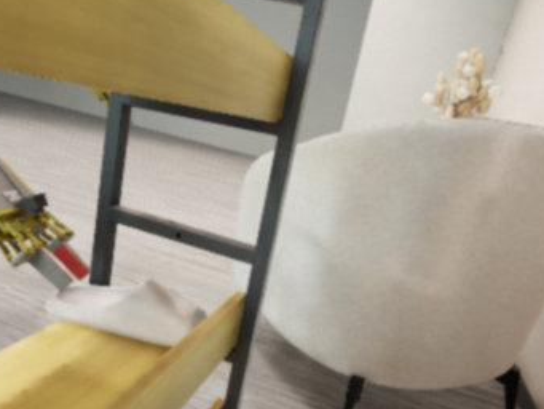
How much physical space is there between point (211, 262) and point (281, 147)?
1332mm

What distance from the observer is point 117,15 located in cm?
27.0

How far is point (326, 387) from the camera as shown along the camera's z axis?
1118 mm

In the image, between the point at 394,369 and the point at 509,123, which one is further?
the point at 394,369

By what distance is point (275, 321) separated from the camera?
1.074 m

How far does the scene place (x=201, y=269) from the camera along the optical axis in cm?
178.1

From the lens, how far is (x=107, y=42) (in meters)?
0.268

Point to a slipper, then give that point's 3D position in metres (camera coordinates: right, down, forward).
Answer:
(145,312), at (-0.185, 0.162, 0.637)

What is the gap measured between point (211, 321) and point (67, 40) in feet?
1.370

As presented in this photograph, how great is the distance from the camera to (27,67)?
222 millimetres

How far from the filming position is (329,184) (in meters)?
0.919

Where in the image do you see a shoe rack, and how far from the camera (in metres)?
(112,7), 0.265 metres

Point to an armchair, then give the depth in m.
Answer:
[396,240], 0.819 m

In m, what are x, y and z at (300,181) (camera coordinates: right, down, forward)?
(0.072, -0.053, 1.010)

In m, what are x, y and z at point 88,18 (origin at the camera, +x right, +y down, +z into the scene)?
(-0.099, -0.101, 0.250)

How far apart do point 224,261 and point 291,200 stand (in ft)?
3.141

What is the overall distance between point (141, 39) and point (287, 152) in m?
0.339

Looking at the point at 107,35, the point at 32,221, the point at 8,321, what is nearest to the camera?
the point at 107,35

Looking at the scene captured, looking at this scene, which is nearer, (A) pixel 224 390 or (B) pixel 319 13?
(B) pixel 319 13

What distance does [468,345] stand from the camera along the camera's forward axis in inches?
34.33
